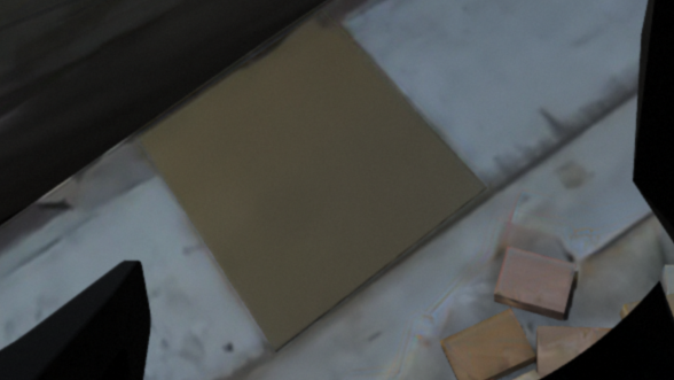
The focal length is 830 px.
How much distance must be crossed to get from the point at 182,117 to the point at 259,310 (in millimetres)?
114

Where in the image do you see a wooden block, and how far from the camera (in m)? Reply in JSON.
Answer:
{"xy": [487, 347], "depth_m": 0.349}

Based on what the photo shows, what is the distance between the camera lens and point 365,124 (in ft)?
1.353

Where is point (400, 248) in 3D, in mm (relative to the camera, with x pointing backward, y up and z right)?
(-385, -27, 29)

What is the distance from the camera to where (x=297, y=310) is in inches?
15.09

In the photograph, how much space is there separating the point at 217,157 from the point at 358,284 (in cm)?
10.0

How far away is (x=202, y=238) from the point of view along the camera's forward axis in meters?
0.406

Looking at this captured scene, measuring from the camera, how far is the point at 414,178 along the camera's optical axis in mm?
397

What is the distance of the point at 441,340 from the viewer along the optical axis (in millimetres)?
354

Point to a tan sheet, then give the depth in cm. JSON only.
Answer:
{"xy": [266, 193], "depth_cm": 40.8}

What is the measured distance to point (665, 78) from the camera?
0.064 feet

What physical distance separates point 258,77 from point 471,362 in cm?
18.4

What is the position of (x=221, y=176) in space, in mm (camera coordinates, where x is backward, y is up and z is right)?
(-416, 7, -58)

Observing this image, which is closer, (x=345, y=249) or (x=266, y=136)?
(x=345, y=249)

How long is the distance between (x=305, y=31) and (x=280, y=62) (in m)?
0.022

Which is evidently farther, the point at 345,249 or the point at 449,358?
the point at 345,249

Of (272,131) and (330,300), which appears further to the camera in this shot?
(272,131)

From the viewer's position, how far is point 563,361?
1.073ft

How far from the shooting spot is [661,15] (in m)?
0.020
